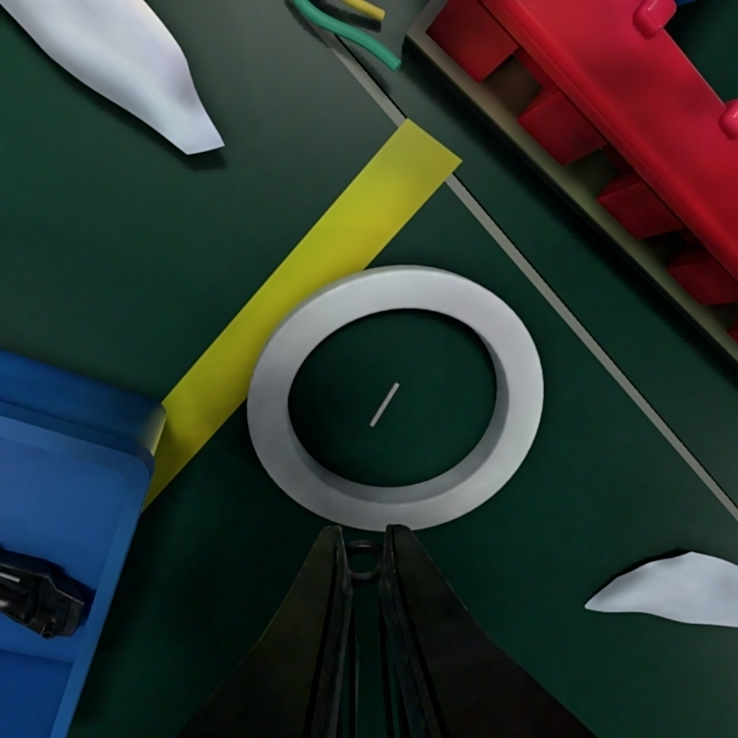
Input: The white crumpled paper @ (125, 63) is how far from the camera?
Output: 13.1 centimeters
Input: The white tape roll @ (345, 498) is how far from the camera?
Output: 18.5 centimeters
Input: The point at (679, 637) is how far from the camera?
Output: 25.0 centimeters
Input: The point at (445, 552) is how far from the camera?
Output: 21.5 centimeters
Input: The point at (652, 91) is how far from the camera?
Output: 12.7 centimeters
